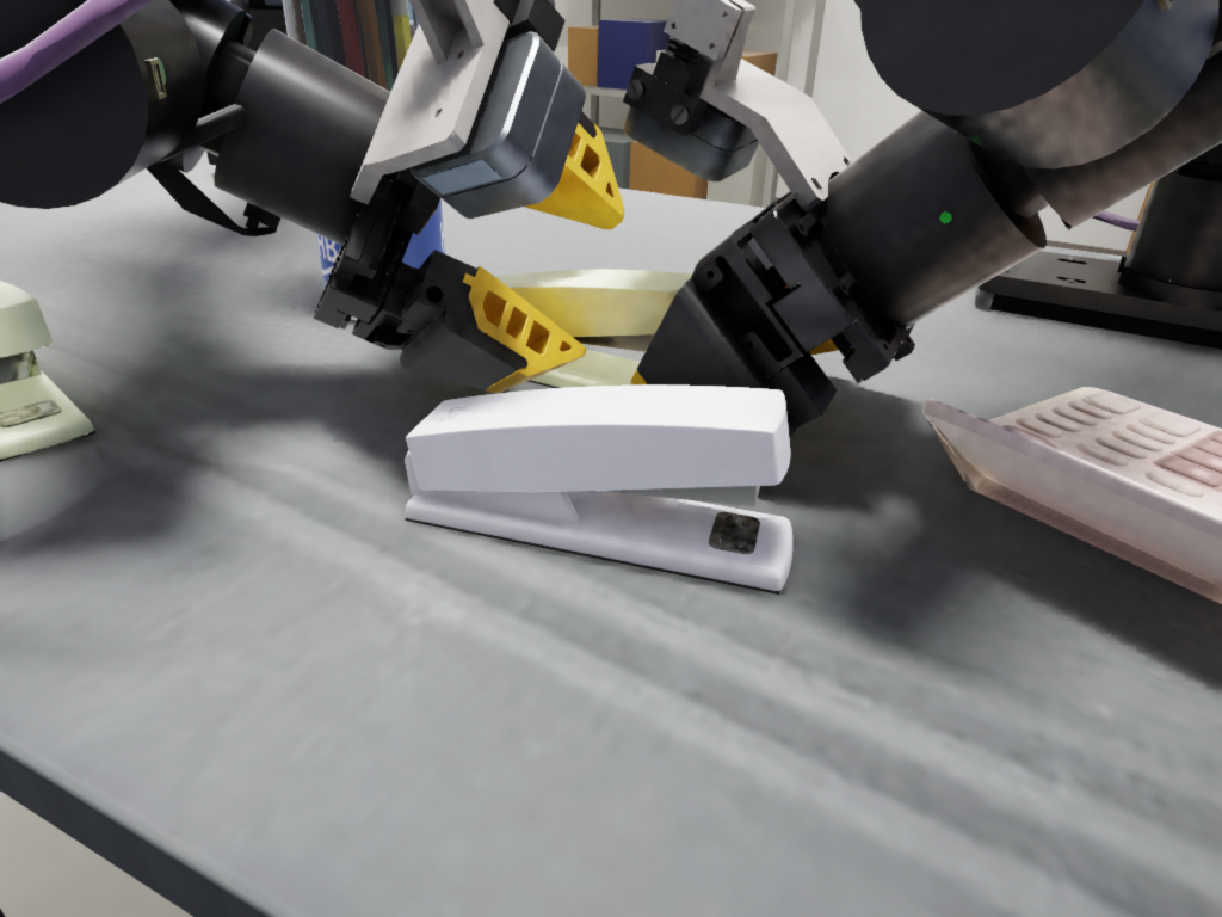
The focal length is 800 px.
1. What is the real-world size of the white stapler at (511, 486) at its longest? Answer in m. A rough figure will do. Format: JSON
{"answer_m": 0.11}
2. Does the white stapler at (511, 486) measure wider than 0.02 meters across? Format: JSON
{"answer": true}
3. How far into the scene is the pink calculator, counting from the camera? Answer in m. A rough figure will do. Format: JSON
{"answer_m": 0.26}
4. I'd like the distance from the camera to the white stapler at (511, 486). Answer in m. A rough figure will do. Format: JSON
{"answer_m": 0.24}
